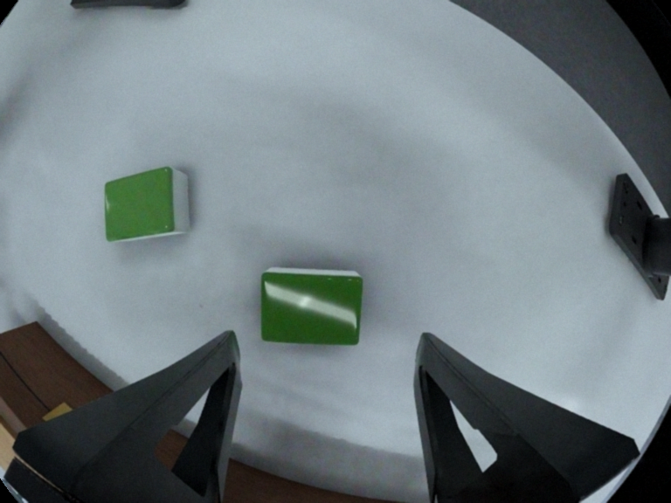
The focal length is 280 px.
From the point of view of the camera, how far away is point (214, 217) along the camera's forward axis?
159 mm

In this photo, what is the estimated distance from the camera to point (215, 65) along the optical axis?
15.2 cm

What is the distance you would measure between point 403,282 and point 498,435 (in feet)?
0.415

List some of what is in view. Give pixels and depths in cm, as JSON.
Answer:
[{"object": "green mahjong tile", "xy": [293, 292], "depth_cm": 13.7}]

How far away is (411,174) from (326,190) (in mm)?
54

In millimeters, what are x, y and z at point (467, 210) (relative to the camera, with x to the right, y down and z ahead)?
(86, -27, 167)

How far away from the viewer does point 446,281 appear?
0.169 m

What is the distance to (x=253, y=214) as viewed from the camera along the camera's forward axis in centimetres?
16.0

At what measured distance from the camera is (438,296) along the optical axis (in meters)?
0.169

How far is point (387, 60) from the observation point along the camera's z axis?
0.520 feet

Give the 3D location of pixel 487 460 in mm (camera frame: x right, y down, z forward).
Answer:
(143, 197, 183)

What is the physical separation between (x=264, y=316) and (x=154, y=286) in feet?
0.289

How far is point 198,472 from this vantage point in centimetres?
6.0

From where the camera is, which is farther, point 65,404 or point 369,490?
point 369,490

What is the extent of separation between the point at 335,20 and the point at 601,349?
15.39 inches

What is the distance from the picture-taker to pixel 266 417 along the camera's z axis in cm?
16.8

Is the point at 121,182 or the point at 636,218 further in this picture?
the point at 636,218
